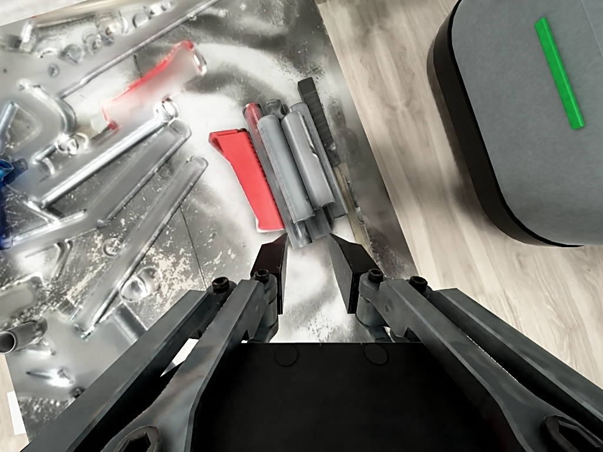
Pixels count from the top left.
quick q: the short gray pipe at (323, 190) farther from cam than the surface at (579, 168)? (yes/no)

No

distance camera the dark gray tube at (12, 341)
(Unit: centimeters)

Around 19.0 centimeters

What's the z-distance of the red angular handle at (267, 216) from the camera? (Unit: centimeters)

Around 19.2 centimeters

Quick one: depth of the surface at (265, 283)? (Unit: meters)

Around 0.064 meters

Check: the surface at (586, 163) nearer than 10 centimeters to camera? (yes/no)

No

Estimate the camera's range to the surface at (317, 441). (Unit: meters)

Around 0.028 meters

